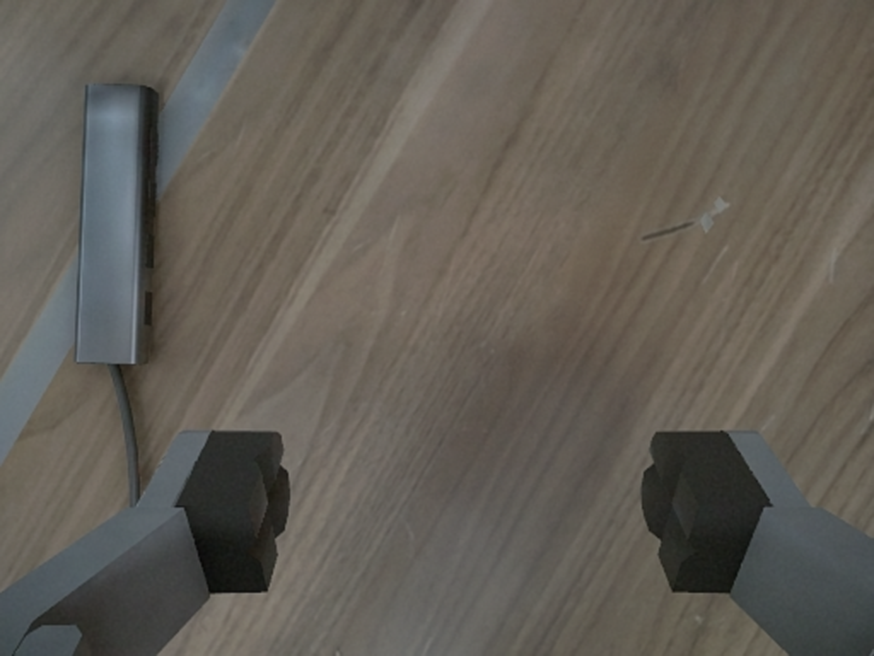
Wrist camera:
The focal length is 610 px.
Q1. Given the gripper's current pointing direction, how far ahead of the fingertips is the grey usb adapter near (x=118, y=202)?
(A) 15.7 cm
(B) 3.5 cm
(C) 9.5 cm
(D) 5.8 cm
A1. A

Q2. Along the approach vector, what's the offset from the TCP to the spot at (x=81, y=311)?
(A) 7.9 cm
(B) 4.7 cm
(C) 13.4 cm
(D) 2.8 cm
A2. C

Q3. Which horizontal and vertical shift centers the end effector on the spot at (x=509, y=67)?
(A) 2.5 cm to the left / 3.2 cm up
(B) 2.5 cm to the right / 3.2 cm down
(C) 2.5 cm to the right / 3.2 cm up
(D) 2.5 cm to the left / 3.2 cm down
A3. C

Q4. What's the remaining forward stroke to the spot at (x=509, y=67)?
(A) 5.0 cm
(B) 9.9 cm
(C) 19.6 cm
(D) 38.9 cm
A4. C

Q5. Hey, is the spot at (x=640, y=187) within 10 cm of your fingertips right now?
(A) Yes
(B) No
A5. B

Q6. For alignment with the grey usb adapter near (x=118, y=202), is a rightward move of the end effector required?
(A) Yes
(B) No
A6. B

Q7. My fingers vs the spot at (x=81, y=311): how far apart, left to right?
(A) 14.5 cm to the left
(B) 14.5 cm to the right
A7. A

